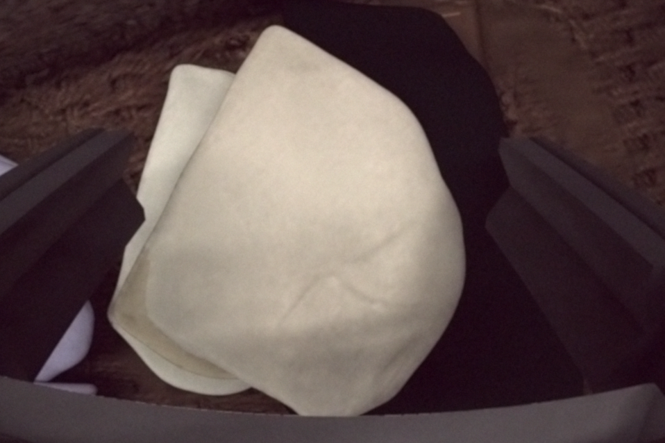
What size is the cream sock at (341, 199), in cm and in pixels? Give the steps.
True size ≈ 7.8 cm
Opposite edges: (241, 380), (397, 98)
Size in pixels = sqrt((397 - 241)^2 + (380 - 98)^2) = 322 px
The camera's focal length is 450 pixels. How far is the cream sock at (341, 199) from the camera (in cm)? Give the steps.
Depth = focal length * true size / size in pixels = 450 * 7.8 / 322 = 10.9 cm
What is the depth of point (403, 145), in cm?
10.1
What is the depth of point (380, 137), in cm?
10.1
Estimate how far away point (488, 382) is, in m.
0.121
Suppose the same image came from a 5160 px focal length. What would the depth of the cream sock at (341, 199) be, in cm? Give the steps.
Depth = focal length * true size / size in pixels = 5160 * 7.8 / 322 = 125.0 cm
